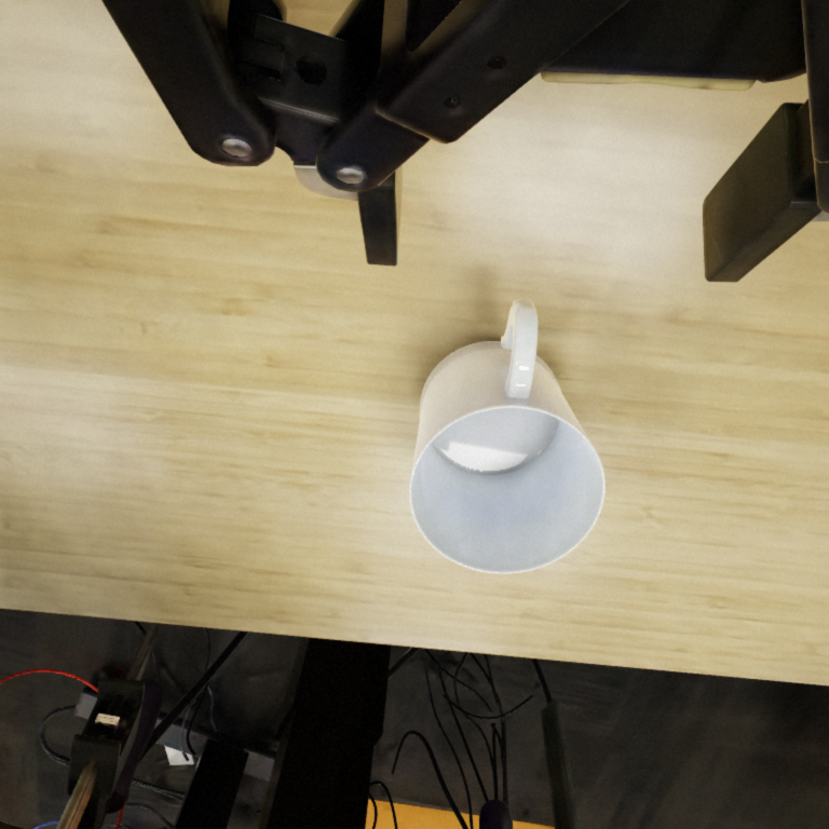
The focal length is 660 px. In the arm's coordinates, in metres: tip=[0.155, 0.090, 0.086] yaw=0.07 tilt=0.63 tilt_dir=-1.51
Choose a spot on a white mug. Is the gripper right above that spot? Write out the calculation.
White mug: pixel (488, 434)
Where the gripper would land: (500, 196)
Offset right in the image ≈ 0.005 m
Offset up in the image ≈ -0.107 m
Image right, in the arm's axes = (cos(yaw), sin(yaw)) = (cos(0.07), sin(0.07)) = (0.998, 0.070)
Image up, in the arm's axes = (-sin(yaw), cos(yaw)) = (-0.070, 0.998)
Move = offset right × image right + offset up × image up = 0.005 × (0.998, 0.070) + (-0.107) × (-0.070, 0.998) = (0.012, -0.106) m
Goal = tip + move = (0.155, 0.090) + (0.012, -0.106) = (0.167, -0.016) m
Distance to move = √(0.012² + (-0.106)²) = 0.107 m
Lined up (within 0.02 m)? 0.107 ≥ 0.02, so no
